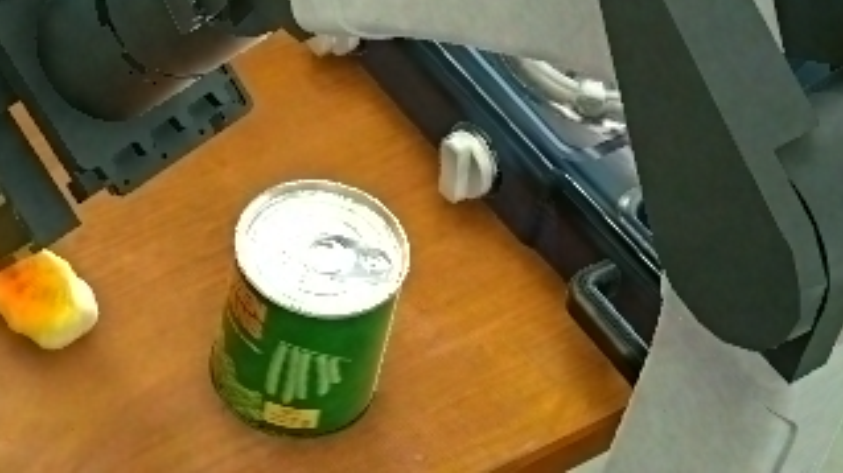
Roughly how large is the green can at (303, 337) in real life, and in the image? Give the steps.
Actual span ≈ 10.4 cm
Opposite edges: (283, 438), (335, 182)
Apparent span = √((335 - 283)² + (438 - 182)²) = 261 px
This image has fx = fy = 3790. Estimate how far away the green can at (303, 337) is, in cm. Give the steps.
Distance from the camera = focal length × actual span / apparent span = 3790 × 10.4 / 261 = 151.0 cm
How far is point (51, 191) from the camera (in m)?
1.41
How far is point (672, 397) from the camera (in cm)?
116.6
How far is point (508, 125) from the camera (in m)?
1.59
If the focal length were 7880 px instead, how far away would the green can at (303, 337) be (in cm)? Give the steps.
Distance from the camera = focal length × actual span / apparent span = 7880 × 10.4 / 261 = 314.0 cm
